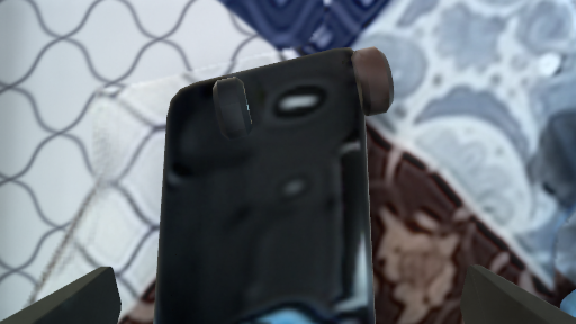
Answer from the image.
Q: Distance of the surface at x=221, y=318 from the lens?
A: It's about 13.4 cm away.
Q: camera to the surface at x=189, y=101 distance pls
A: I'd estimate 13.9 cm.
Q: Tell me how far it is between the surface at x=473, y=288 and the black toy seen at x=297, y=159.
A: 6.2 cm
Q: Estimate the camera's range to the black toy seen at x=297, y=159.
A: Looks like 13.8 cm.
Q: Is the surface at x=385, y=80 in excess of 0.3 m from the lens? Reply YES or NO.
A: NO
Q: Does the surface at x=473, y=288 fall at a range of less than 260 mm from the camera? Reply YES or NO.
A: YES
